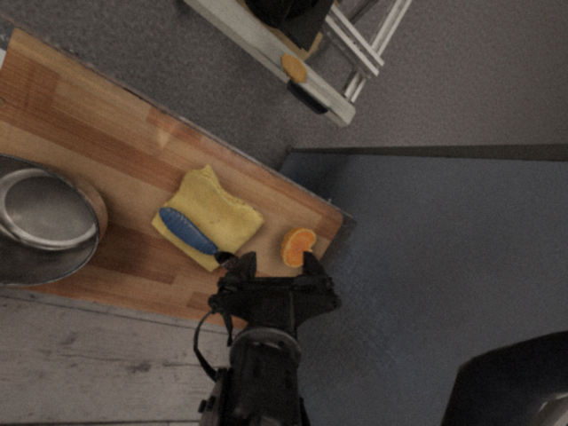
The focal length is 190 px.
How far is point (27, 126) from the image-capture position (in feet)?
0.590

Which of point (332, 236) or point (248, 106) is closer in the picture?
point (332, 236)

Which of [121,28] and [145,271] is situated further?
[121,28]

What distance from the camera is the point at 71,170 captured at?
0.198m

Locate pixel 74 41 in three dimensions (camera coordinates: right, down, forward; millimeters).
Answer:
(-624, -513, 575)

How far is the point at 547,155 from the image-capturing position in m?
0.177

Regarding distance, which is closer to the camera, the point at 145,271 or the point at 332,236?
the point at 145,271

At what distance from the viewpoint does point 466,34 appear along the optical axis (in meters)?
0.940

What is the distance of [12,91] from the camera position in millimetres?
171

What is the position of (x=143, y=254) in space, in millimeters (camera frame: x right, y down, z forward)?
(-178, 52, 243)

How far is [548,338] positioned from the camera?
27 mm

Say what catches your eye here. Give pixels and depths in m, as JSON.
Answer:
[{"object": "yellow napkin", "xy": [223, 210], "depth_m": 0.232}, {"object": "fork", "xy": [185, 224], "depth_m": 0.222}, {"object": "orange toy food", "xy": [302, 241], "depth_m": 0.270}]

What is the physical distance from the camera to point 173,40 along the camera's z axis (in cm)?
63.8

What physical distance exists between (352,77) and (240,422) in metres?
0.356

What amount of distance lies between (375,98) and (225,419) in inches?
44.44

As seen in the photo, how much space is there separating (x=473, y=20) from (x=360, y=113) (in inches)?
28.39

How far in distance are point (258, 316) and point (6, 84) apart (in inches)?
11.49

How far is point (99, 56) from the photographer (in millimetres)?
599
